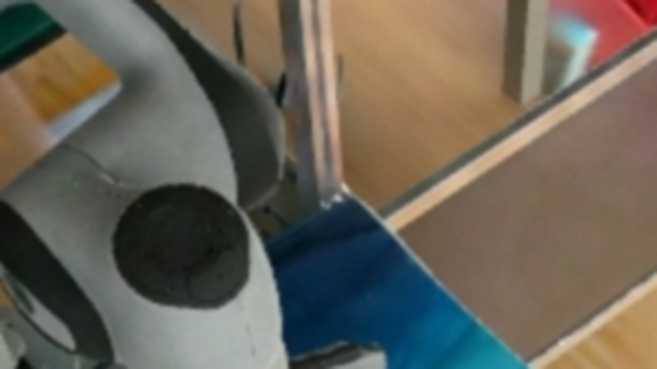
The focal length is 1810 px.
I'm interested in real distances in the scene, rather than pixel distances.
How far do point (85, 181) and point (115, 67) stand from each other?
101mm

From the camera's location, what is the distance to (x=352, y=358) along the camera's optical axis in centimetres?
104.0

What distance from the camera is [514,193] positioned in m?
1.889

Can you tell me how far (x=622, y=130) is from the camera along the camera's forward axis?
1954mm

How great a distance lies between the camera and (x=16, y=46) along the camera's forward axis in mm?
1791

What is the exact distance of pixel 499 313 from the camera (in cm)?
206.7

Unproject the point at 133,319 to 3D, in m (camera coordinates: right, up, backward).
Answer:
(-0.098, -0.068, -0.901)

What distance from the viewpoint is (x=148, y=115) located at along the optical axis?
0.982 metres

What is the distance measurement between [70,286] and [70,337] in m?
0.035

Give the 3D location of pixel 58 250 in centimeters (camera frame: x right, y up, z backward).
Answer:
(-14.1, -3.4, -94.1)

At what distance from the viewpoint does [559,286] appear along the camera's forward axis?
6.974 ft

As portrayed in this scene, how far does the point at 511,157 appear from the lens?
1.831m

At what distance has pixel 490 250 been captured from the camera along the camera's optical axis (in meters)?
1.942

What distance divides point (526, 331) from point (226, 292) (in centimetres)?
129.8

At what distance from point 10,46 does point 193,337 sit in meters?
0.946

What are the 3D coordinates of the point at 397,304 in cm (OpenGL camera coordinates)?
(6.1, -10.5, -158.5)
